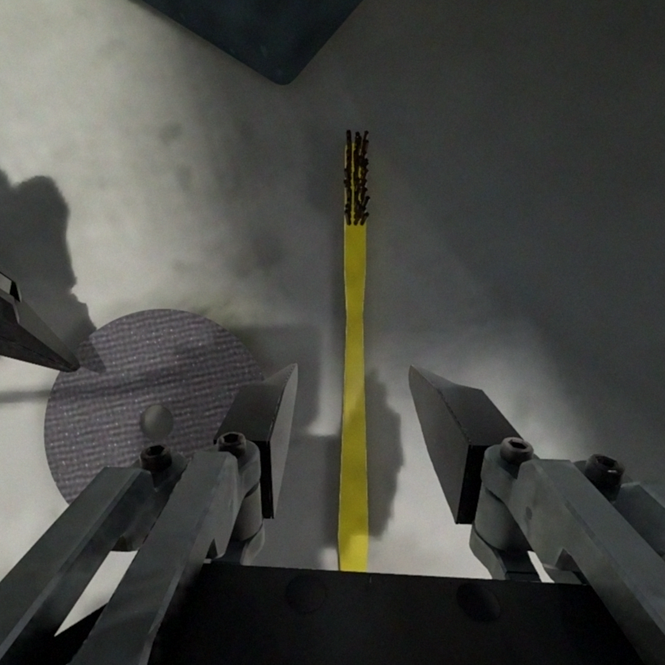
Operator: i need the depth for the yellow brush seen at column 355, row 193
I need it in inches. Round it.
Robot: 7 inches
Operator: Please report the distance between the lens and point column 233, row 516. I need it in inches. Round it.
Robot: 2 inches
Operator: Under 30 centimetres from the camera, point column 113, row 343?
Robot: yes
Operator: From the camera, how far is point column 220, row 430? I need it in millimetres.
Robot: 79 millimetres
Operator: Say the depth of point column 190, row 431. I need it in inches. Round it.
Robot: 6 inches
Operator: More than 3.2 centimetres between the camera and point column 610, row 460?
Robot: yes
